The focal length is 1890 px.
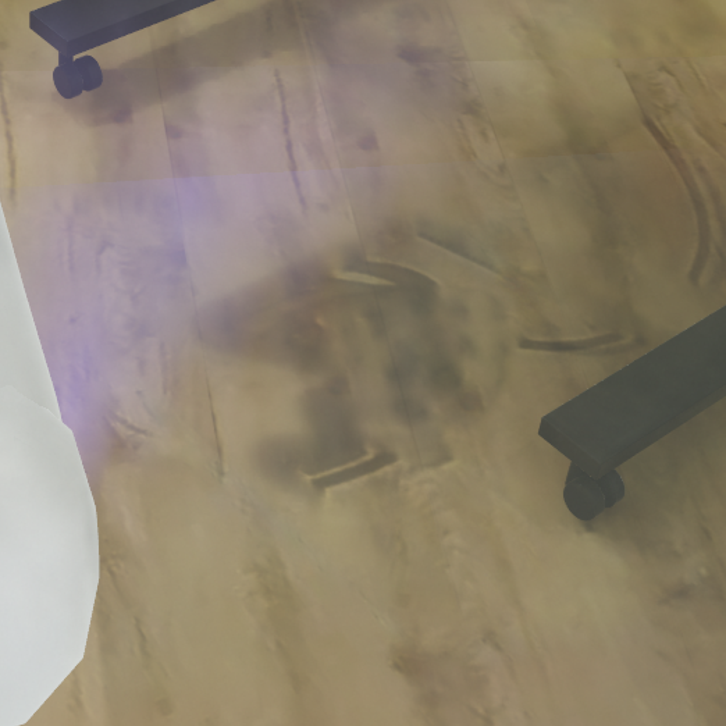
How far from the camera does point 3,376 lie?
246 millimetres

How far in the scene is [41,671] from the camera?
0.781ft

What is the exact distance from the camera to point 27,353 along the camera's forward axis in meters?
0.26

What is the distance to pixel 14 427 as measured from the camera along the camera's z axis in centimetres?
23.7
